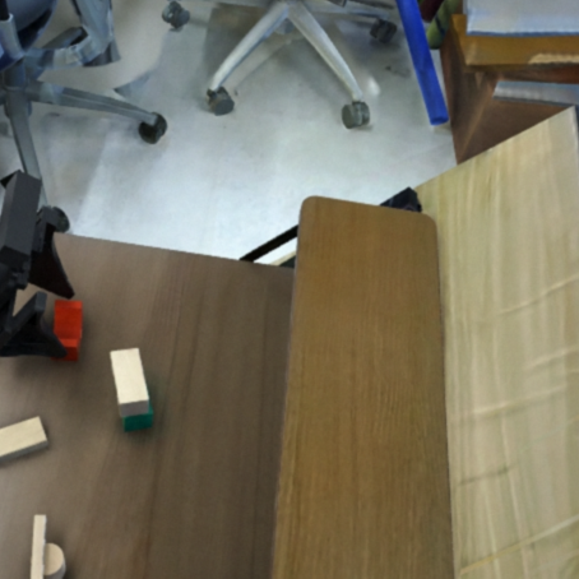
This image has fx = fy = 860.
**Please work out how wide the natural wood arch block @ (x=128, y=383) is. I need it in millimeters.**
31 mm

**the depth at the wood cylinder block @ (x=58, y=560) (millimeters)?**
766 mm

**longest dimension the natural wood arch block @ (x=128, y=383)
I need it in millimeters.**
67 mm

